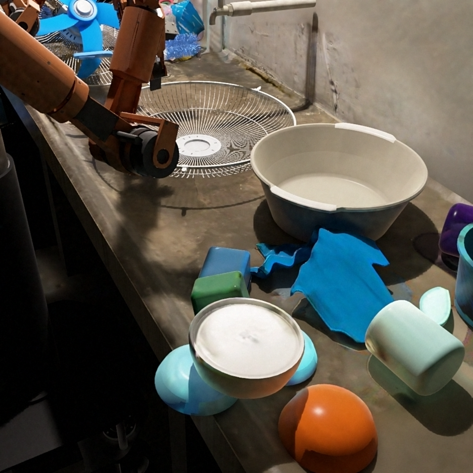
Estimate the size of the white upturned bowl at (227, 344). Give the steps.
Actual size ≈ 13.8 cm
Opposite edges: (190, 325), (297, 369)
Size in the image = sqrt((297 - 190)^2 + (369 - 325)^2) = 116 px
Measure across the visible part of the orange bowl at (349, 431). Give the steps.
Actual size ≈ 11.4 cm
Opposite edges: (278, 428), (375, 428)
Size in the image = 375 - 278 = 97 px
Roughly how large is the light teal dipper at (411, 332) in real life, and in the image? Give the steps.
Actual size ≈ 12.2 cm
Opposite edges: (400, 300), (433, 393)
Size in the image = sqrt((433 - 400)^2 + (393 - 300)^2) = 99 px
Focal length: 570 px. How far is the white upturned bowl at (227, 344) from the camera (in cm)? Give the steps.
Distance = focal length * actual size / size in the image = 570 * 13.8 / 116 = 67.8 cm
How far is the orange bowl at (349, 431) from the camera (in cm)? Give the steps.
Distance = focal length * actual size / size in the image = 570 * 11.4 / 97 = 67.0 cm
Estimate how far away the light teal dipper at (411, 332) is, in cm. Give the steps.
Distance = focal length * actual size / size in the image = 570 * 12.2 / 99 = 70.2 cm
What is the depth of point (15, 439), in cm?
126.4
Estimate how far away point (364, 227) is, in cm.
94.0
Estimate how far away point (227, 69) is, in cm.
168.1
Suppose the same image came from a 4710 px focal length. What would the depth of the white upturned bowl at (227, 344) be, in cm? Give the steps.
Distance = focal length * actual size / size in the image = 4710 * 13.8 / 116 = 560.3 cm
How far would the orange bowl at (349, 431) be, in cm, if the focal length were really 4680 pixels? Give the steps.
Distance = focal length * actual size / size in the image = 4680 * 11.4 / 97 = 550.0 cm
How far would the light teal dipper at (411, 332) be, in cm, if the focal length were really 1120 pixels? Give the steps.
Distance = focal length * actual size / size in the image = 1120 * 12.2 / 99 = 138.0 cm
